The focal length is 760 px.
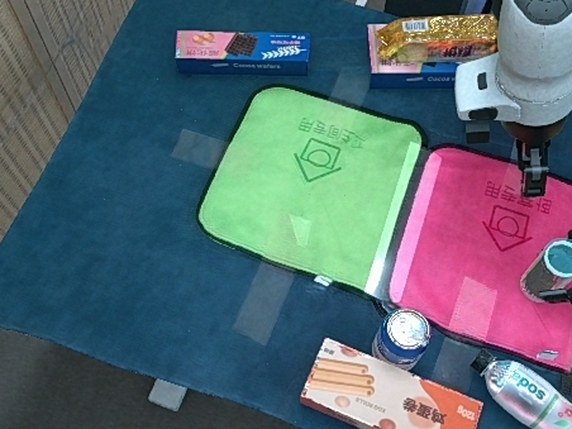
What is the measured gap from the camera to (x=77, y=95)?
1818mm

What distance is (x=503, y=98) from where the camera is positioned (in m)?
0.810

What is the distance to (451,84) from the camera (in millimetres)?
1213

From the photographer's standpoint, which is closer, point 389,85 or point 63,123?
point 389,85

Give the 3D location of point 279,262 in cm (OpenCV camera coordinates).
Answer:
(-1.0, 7.0, 109.4)

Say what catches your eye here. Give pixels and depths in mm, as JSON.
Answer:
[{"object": "drink bottle", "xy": [516, 400], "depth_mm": 960}, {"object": "green mat", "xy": [363, 157], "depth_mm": 1168}, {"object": "orange biscuit box", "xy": [403, 413], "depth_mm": 956}]

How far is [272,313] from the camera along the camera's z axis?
1.065m

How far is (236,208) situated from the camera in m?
1.131

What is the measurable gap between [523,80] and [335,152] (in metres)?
0.437

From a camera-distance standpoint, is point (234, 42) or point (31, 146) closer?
point (234, 42)

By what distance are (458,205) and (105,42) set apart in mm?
1130

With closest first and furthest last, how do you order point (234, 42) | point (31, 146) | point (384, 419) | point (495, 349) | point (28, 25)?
point (384, 419)
point (495, 349)
point (234, 42)
point (28, 25)
point (31, 146)

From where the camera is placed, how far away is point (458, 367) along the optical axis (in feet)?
3.388

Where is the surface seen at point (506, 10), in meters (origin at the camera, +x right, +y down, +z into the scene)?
(0.207, -0.191, 0.713)

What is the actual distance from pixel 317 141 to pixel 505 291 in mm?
362

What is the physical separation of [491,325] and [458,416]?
0.159m

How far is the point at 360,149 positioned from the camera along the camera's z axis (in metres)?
1.174

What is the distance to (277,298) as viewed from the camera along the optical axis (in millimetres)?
1074
